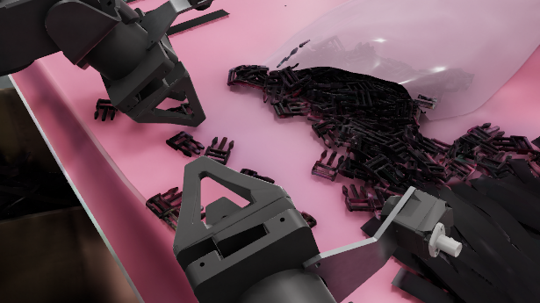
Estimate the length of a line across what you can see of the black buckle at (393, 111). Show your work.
Physical size ≈ 3.4 cm
Edges: (376, 111), (411, 111)
Size in pixels = 411 − 376 = 35 px
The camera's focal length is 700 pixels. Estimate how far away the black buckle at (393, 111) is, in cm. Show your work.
Depth = focal length × physical size ÷ size in pixels = 700 × 3.4 ÷ 35 = 68.0 cm
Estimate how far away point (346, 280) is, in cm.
37.6
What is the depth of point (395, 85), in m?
0.742
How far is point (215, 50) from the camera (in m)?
0.820
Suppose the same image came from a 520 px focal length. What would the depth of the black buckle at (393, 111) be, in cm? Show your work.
Depth = focal length × physical size ÷ size in pixels = 520 × 3.4 ÷ 35 = 50.5 cm
